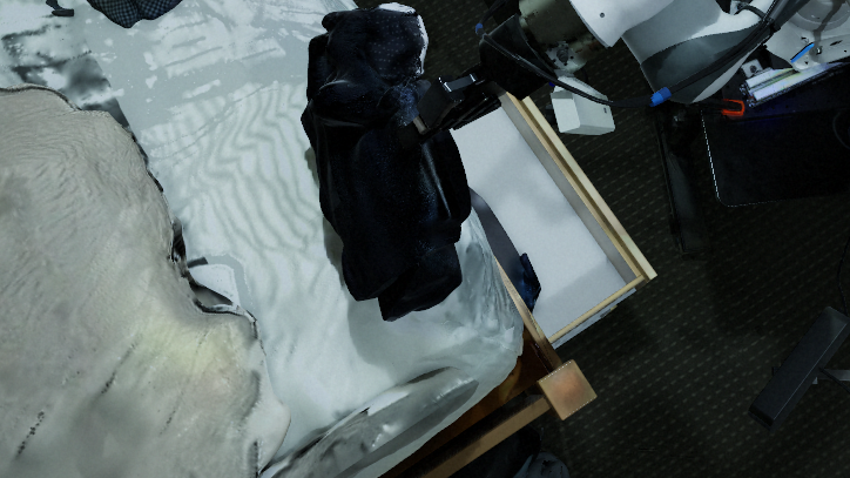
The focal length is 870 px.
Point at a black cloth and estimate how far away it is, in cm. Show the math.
Position in the image: (404, 234)
Endpoints: (342, 10), (426, 309)
Apparent span = √((426 - 342)² + (309 - 10)²) = 311 px
Physical span ≈ 35.8 cm
Distance = focal length · physical span / apparent span = 870 · 35.8 / 311 = 100.1 cm
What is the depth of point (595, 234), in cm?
197.1
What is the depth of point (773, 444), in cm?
216.0
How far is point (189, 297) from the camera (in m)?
1.139
